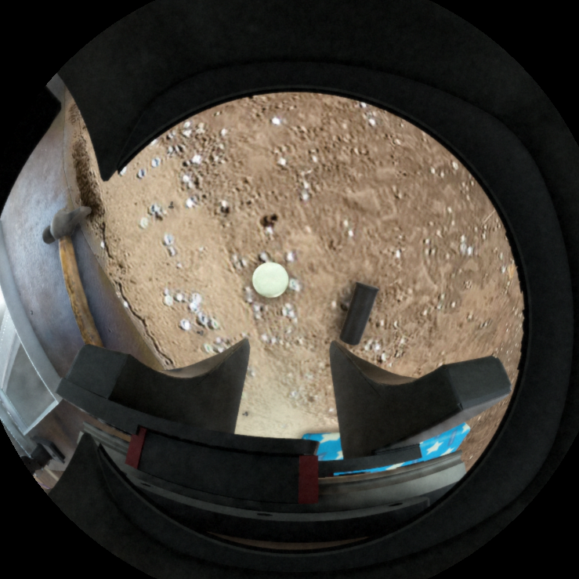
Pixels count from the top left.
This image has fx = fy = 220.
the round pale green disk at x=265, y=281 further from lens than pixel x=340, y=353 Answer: yes
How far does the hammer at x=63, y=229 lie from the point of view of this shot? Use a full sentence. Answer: Looking through the camera, the hammer at x=63, y=229 is about 15.4 cm away.
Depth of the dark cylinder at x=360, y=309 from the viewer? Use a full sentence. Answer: The camera is separated from the dark cylinder at x=360, y=309 by 20.4 cm.
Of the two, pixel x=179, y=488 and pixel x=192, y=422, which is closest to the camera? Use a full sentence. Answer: Between pixel x=192, y=422 and pixel x=179, y=488, the nearer to the camera turns out to be pixel x=179, y=488.
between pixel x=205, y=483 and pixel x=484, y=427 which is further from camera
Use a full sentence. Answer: Of the pair pixel x=205, y=483 and pixel x=484, y=427, the one farther out is pixel x=484, y=427.
